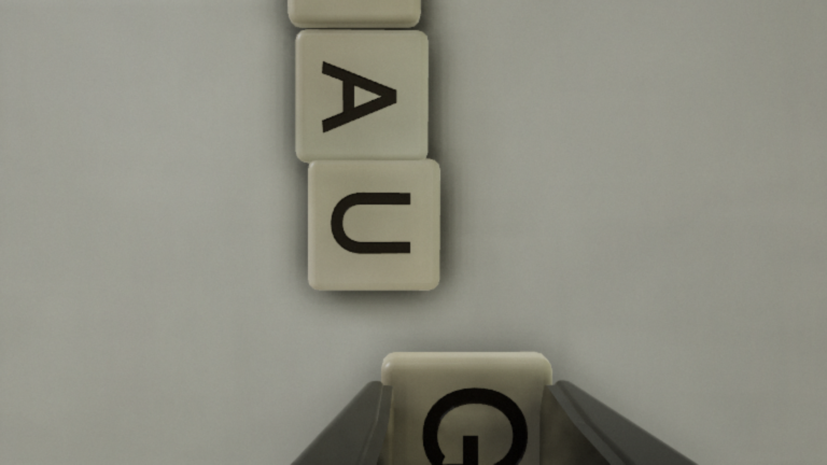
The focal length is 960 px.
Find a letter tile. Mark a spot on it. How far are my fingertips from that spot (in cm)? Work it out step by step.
Where the fingertips would meet: pixel (461, 408), depth ≈ 10.5 cm
Letter tile: pixel (376, 72), depth ≈ 13.6 cm
Forward = object depth - fingertip depth = 13.6 - 10.5 = 3.1 cm
Right of the fingertips ≈ -1.0 cm
Down from the fingertips ≈ -4.2 cm
Straight-line distance = sqrt(forward^2 + right^2 + down^2) = sqrt(3.1^2 + (-1.0)^2 + (-4.2)^2) = 5.3 cm
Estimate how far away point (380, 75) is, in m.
0.136
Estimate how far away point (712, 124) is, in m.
0.143
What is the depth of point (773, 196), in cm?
14.4
